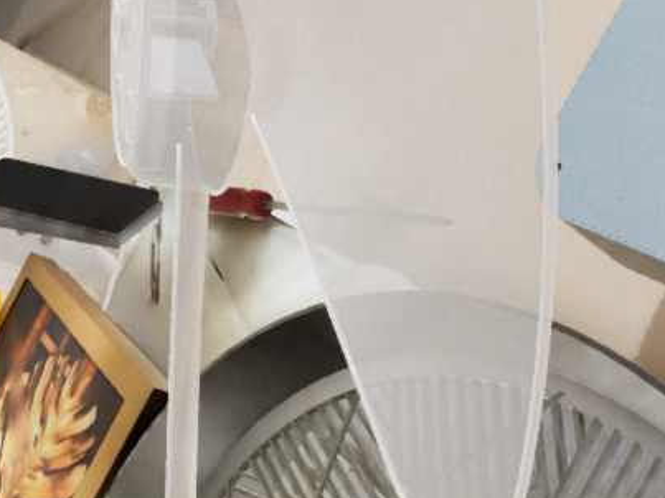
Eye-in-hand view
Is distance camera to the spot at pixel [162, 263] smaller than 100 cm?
yep
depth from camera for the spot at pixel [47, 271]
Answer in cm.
55 cm
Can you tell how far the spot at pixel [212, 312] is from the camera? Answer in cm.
55 cm
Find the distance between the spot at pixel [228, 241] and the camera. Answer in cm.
57 cm
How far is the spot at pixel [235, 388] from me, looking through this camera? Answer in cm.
41 cm
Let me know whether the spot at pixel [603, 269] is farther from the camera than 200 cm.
nope
